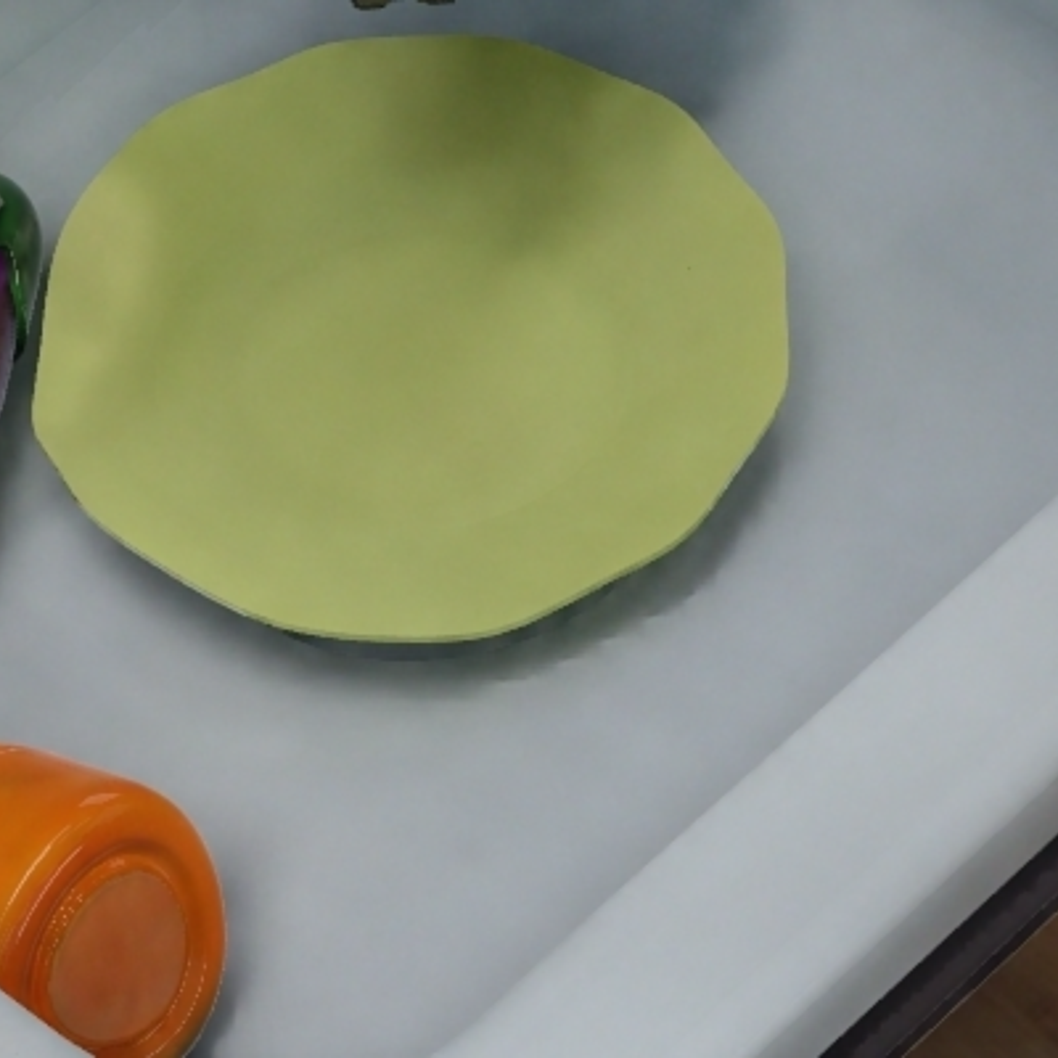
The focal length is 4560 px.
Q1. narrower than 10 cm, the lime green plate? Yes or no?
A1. Yes

